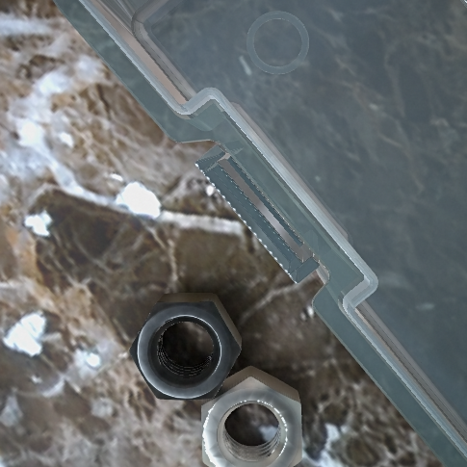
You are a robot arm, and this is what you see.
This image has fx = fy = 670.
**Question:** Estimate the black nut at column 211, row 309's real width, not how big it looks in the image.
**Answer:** Just about 21 millimeters.

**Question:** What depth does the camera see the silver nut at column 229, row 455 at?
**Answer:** It's about 143 millimeters away.

